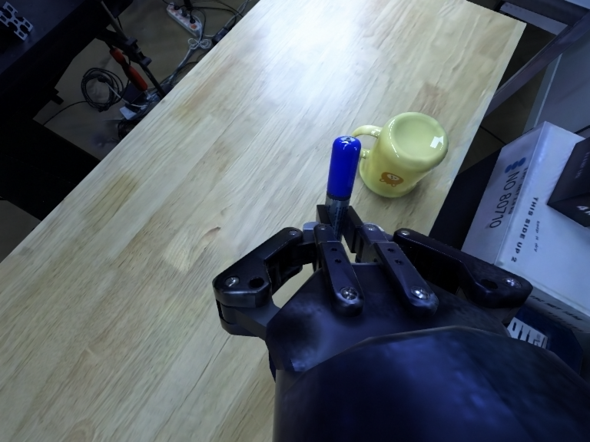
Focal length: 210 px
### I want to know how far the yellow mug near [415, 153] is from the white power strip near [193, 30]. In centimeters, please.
170.0 centimeters

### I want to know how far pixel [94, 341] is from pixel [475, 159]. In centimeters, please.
157.5 centimeters

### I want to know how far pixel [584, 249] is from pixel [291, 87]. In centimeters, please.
70.2 centimeters

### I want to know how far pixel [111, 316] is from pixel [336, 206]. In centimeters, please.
34.3 centimeters

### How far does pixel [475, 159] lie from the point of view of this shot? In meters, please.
1.129 meters

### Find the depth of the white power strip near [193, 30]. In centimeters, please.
130.4 centimeters

